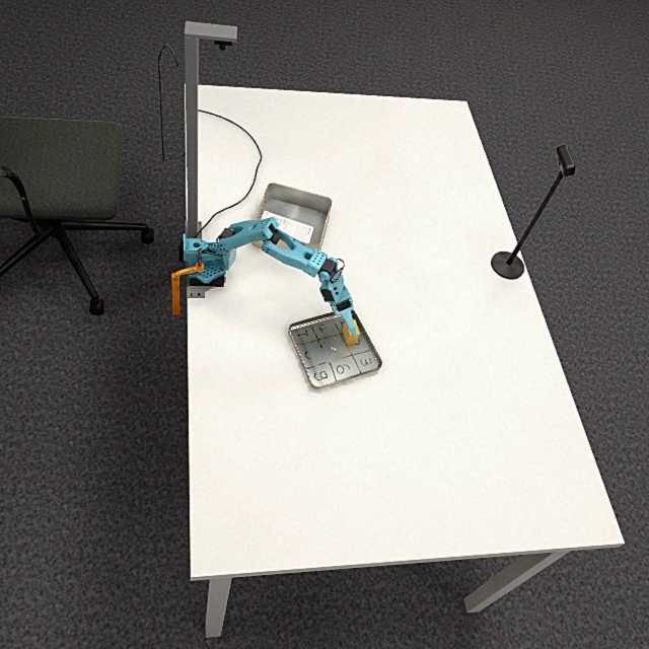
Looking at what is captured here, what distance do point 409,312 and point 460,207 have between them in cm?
41.7

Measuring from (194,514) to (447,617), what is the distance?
104.0cm

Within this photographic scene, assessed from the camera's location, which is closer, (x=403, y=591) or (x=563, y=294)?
(x=403, y=591)

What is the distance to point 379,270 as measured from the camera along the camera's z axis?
5.654 feet

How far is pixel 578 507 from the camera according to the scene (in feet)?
4.724

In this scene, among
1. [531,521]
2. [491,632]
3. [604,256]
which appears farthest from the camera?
[604,256]

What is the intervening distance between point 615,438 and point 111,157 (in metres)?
1.966

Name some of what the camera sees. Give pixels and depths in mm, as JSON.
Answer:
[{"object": "deep metal bin", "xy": [318, 206], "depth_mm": 1787}, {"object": "silver metal tray lid", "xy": [321, 349], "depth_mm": 1558}]

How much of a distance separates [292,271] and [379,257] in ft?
0.765

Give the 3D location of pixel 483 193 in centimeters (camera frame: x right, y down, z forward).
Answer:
(44.9, -37.1, 194.9)

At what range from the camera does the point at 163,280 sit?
251.1 cm

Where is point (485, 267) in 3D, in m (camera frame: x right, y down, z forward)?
(0.417, -0.149, 1.788)

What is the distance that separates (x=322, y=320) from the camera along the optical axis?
1604 mm

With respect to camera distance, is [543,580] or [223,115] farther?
[543,580]

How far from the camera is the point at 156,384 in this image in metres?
2.268

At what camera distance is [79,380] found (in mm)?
2231

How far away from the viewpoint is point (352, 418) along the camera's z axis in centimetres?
147.3

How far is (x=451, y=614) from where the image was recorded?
78.83 inches
